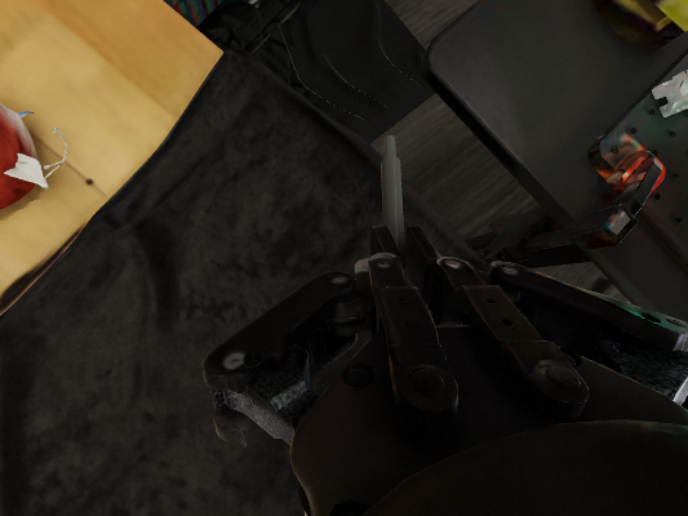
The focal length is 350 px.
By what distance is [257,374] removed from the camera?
0.287ft

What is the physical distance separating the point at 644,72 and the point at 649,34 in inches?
1.19

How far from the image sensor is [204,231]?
0.26m

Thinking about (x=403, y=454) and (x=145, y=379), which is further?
(x=145, y=379)

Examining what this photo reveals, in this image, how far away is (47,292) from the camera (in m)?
0.24

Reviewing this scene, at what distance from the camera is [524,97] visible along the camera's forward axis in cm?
29.4

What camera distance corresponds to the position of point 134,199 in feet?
0.82

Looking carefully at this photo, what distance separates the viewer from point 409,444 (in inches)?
2.70

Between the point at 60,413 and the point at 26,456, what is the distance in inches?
1.24

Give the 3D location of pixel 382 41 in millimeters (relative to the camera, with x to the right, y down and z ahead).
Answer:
(137, -775, 1252)

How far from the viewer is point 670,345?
90mm

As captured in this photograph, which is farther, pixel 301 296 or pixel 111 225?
pixel 111 225

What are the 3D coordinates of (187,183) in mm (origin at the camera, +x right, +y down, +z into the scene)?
(-117, -55, 257)

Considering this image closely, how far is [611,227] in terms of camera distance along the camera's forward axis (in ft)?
0.79

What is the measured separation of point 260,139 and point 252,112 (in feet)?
0.07

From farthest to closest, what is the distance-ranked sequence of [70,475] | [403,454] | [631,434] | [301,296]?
[70,475], [301,296], [403,454], [631,434]

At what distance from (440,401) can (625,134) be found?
0.33 m

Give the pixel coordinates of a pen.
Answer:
(394,172)
